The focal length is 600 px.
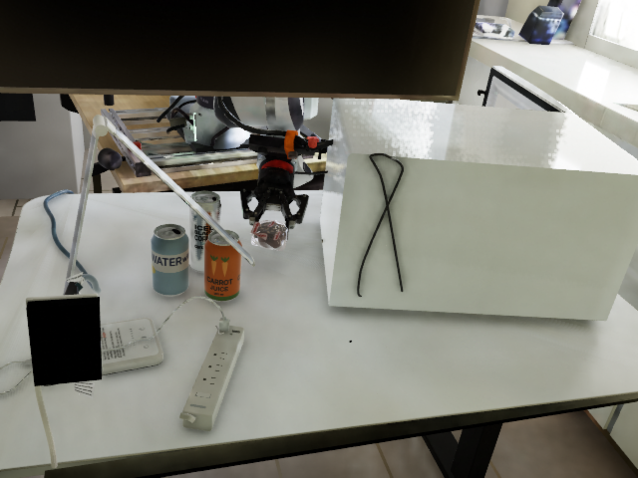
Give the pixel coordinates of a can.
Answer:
(167,270)

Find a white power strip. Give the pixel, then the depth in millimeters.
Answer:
[223,355], 927 millimeters

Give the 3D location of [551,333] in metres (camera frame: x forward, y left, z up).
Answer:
(1.116, -0.430, -0.174)

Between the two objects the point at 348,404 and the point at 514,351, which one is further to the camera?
the point at 514,351

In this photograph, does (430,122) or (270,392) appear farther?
(430,122)

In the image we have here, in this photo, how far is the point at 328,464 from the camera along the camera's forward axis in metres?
1.73

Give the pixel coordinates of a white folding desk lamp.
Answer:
(98,129)

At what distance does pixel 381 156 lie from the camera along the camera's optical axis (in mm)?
958

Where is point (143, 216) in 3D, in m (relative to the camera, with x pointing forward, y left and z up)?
(1.350, 0.393, 0.050)

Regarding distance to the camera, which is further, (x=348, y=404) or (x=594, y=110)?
(x=594, y=110)

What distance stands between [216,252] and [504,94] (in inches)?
37.95

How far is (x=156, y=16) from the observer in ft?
1.72

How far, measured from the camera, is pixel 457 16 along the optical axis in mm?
597

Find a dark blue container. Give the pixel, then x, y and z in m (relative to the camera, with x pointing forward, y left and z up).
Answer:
(536, 25), at (2.600, -0.938, 0.921)

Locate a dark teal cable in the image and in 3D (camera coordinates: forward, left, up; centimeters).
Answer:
(45, 202), at (133.8, 60.7, 8.1)

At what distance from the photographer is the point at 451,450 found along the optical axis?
1793mm

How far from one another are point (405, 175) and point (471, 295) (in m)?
0.27

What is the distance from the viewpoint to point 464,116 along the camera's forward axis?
1204mm

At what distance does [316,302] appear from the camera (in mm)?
1127

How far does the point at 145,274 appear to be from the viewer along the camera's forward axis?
1150 millimetres

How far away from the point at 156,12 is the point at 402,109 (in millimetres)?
750

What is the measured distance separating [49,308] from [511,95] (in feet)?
4.21
